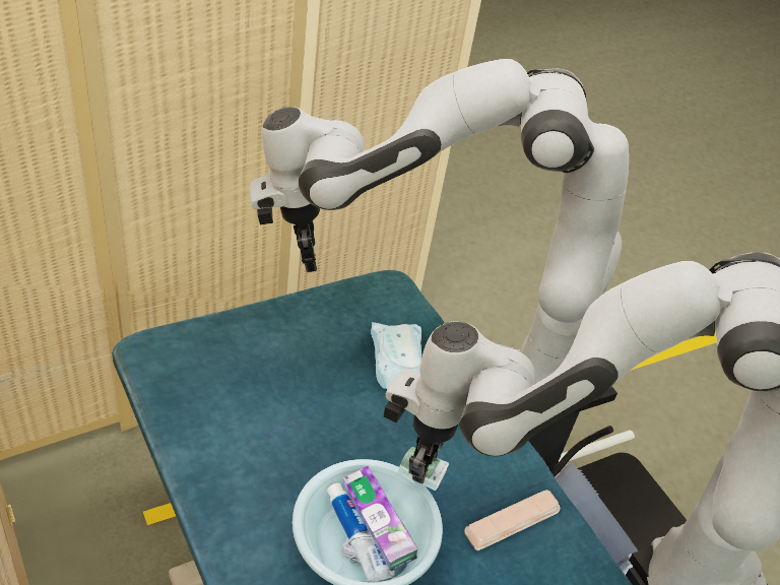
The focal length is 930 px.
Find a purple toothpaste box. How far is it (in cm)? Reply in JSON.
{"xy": [364, 485], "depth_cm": 165.9}
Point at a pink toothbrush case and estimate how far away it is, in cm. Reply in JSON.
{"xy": [510, 524], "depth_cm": 172.8}
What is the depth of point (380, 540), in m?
1.593
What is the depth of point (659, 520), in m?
2.474
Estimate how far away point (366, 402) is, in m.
1.920
